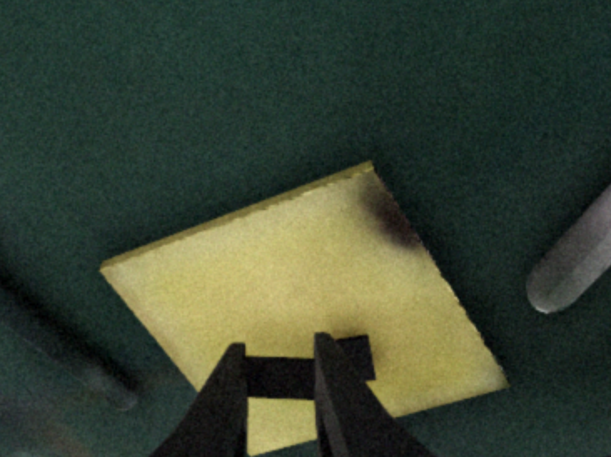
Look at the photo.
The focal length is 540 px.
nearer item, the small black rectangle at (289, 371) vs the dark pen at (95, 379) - the small black rectangle
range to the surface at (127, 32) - 9.8 centimetres
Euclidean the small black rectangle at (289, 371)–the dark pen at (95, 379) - 5.7 centimetres
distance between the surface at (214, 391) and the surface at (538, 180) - 8.1 centimetres
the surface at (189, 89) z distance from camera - 10.5 centimetres
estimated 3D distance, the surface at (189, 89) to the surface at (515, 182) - 7.2 centimetres
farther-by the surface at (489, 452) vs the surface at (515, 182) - 4.9 centimetres
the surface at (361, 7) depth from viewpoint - 9.9 centimetres
